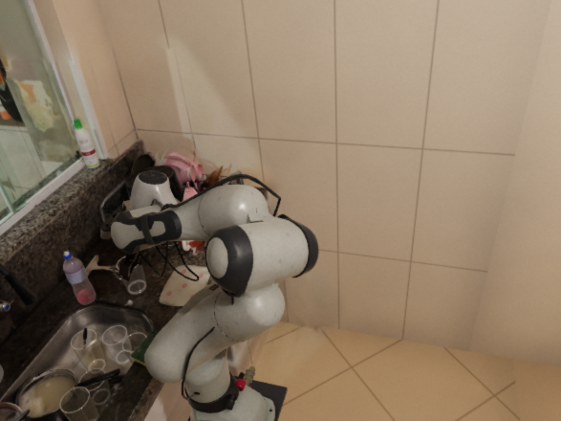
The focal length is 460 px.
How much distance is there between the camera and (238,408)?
114.4cm

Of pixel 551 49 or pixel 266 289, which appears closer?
pixel 266 289

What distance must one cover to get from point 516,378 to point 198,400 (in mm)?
1706

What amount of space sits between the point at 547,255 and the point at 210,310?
1560mm

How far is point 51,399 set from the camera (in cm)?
140.0

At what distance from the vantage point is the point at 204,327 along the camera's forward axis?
0.90 metres

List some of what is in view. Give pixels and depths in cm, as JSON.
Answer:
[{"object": "pink bottle", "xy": [80, 276], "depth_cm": 155.9}, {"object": "white bottle", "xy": [85, 137], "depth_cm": 179.4}]

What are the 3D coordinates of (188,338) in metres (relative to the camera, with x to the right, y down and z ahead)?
(-0.184, 0.255, 0.930)

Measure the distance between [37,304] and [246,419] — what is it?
92.9 cm

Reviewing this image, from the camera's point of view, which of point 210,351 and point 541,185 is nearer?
point 210,351

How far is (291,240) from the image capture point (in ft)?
2.67

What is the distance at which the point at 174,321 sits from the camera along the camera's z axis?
994 mm

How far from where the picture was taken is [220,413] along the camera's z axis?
112.9 centimetres

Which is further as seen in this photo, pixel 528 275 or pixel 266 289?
pixel 528 275

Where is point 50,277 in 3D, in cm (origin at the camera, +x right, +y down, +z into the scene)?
(-83.0, 24.2, 167.4)

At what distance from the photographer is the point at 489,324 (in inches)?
85.45

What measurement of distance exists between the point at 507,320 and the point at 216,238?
6.005 feet

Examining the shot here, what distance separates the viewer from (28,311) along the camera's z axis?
1.59 metres
